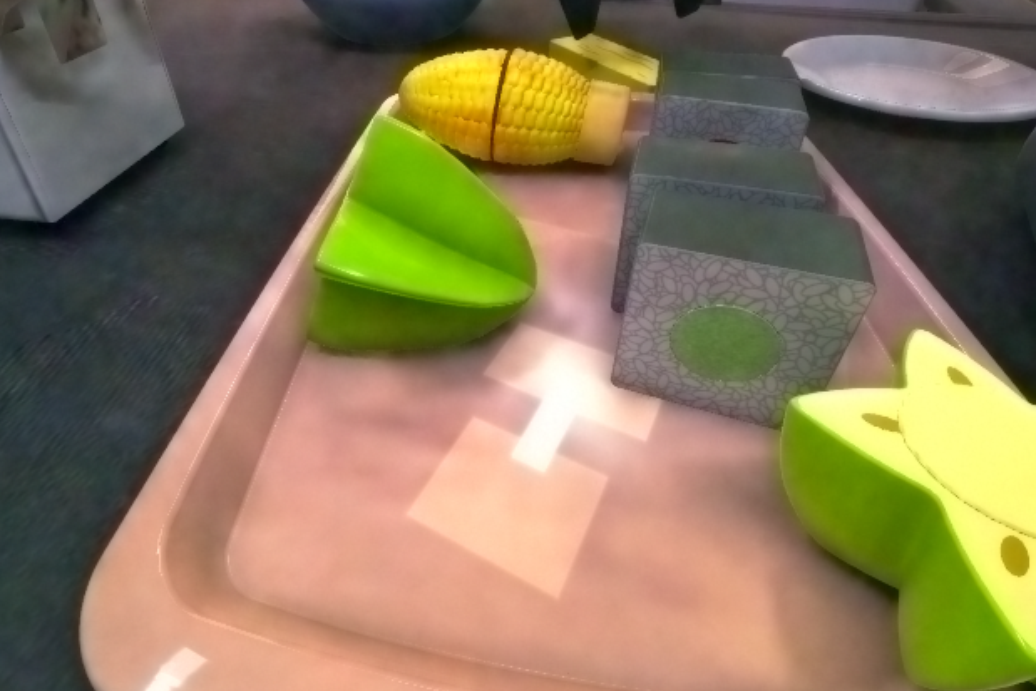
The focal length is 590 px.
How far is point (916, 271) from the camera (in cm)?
13.7
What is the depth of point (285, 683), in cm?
7.4
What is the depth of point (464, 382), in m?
0.127
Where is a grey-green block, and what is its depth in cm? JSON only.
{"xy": [787, 71], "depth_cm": 16.8}
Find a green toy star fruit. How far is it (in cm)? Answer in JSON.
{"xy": [394, 220], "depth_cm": 12.3}
